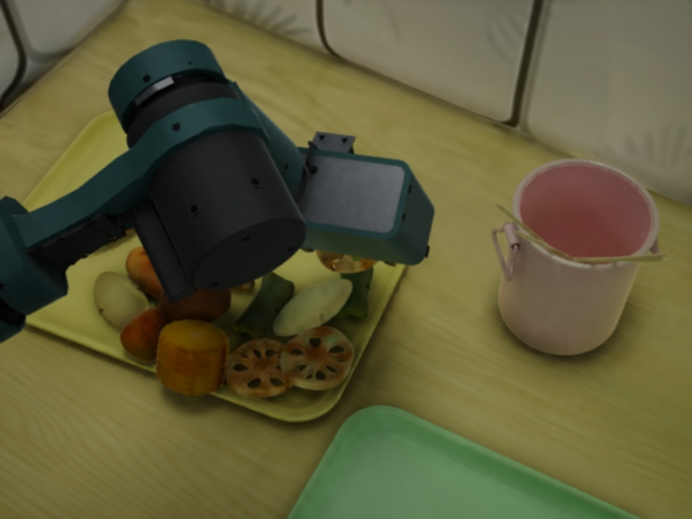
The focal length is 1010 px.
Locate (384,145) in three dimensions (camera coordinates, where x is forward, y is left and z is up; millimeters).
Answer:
(863, -33, 98)

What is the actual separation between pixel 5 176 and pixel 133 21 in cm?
21.6

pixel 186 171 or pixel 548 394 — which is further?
pixel 548 394

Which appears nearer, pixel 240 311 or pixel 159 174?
pixel 159 174

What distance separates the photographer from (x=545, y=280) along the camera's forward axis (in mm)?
668

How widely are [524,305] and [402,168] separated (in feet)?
0.633

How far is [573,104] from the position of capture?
32.11 inches

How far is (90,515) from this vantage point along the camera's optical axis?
2.152 feet

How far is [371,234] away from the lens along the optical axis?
0.551m

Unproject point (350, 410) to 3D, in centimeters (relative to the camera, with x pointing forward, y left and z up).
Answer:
(70.5, -0.3, -10.6)

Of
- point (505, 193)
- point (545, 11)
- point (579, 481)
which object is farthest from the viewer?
point (505, 193)

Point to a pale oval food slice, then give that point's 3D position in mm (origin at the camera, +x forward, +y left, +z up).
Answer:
(319,312), at (729, 19, -38)

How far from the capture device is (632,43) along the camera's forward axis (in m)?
0.746

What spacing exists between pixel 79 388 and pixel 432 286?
0.270 meters

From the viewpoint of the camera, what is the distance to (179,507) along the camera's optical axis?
0.660 metres

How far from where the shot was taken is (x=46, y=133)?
0.869m

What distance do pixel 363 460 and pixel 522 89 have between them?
13.59 inches

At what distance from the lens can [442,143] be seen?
2.836ft
